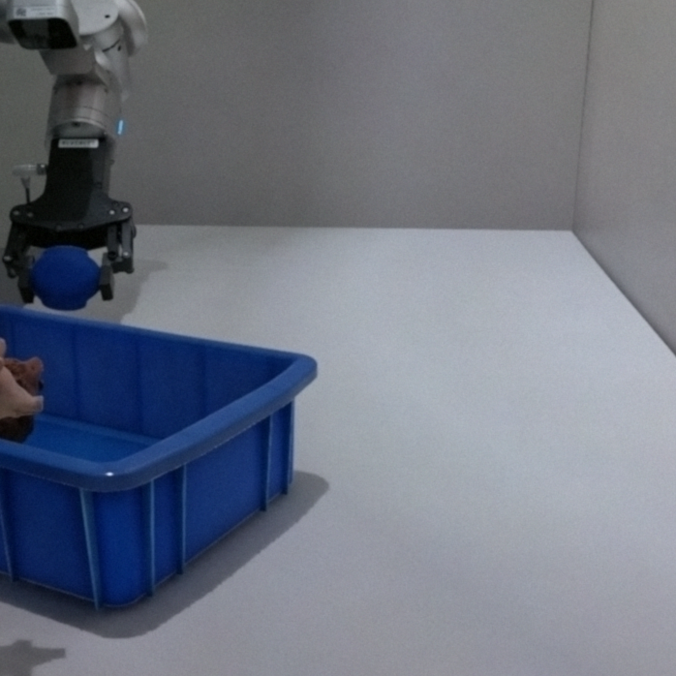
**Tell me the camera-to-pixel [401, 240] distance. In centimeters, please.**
121.4 cm.

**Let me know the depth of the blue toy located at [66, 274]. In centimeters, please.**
76.7 cm.

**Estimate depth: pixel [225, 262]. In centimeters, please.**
110.4 cm.

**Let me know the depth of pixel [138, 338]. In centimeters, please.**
62.8 cm.

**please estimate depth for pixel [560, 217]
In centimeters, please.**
126.9 cm.

